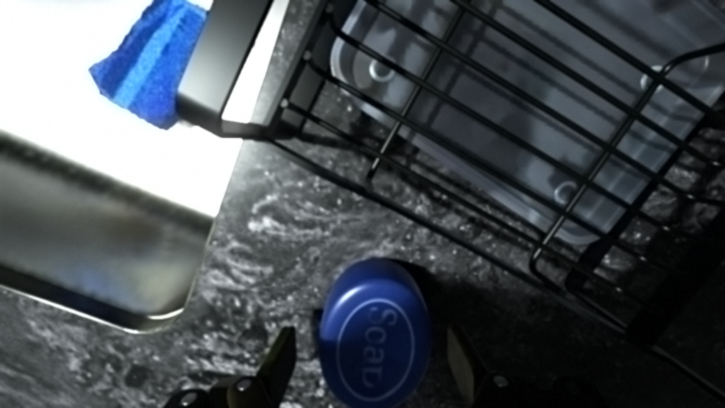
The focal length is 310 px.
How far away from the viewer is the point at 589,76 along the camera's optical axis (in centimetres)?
14.6

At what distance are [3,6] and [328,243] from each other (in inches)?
14.92

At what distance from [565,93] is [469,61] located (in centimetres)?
6.5

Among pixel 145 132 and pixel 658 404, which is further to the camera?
pixel 145 132

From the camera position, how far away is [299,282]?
170 mm

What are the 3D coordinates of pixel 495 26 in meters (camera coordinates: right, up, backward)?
(0.050, 0.067, -0.115)

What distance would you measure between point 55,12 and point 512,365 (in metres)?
0.464

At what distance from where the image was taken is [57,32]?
10.98 inches

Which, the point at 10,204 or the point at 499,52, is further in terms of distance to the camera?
the point at 10,204

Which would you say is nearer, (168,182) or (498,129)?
(498,129)

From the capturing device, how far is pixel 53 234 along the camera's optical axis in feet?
0.732

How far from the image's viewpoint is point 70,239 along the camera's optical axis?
0.740ft

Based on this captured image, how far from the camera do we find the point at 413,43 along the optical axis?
14.3 cm

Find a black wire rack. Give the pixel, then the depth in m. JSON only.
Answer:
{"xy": [541, 123], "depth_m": 0.151}

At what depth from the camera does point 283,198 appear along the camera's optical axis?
16.1 cm

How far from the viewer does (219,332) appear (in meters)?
0.176

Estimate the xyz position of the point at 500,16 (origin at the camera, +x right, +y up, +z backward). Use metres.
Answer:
(0.064, 0.086, -0.141)

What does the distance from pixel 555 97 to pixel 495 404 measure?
136mm
